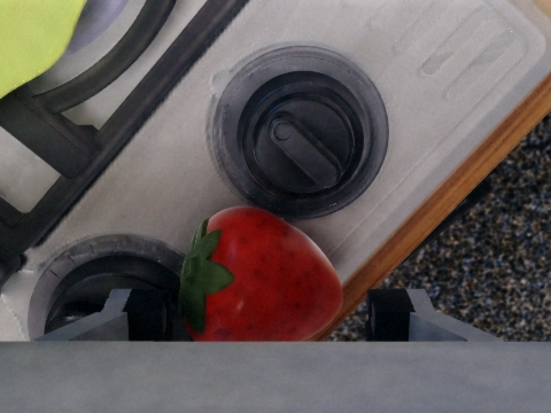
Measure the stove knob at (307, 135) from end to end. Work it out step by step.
Physical span ≈ 3.6 cm
Edge pixels: (236, 135), (368, 135)
Apparent span = 368 − 236 = 132 px
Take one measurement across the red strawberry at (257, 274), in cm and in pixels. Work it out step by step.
Physical span ≈ 4.2 cm
Edge pixels: (180, 274), (336, 274)
Apparent span = 336 − 180 = 156 px
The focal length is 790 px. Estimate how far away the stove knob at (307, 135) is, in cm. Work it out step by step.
Distance = focal length × physical span / apparent span = 790 × 3.6 / 132 = 21.5 cm
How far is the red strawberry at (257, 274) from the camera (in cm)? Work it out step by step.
Distance = focal length × physical span / apparent span = 790 × 4.2 / 156 = 21.3 cm
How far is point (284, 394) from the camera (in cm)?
13.4
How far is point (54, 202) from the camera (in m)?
0.217
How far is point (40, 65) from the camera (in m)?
0.187
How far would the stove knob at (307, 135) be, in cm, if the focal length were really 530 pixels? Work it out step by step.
Distance = focal length × physical span / apparent span = 530 × 3.6 / 132 = 14.5 cm
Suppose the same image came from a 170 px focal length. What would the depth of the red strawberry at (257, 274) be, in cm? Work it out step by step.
Distance = focal length × physical span / apparent span = 170 × 4.2 / 156 = 4.6 cm
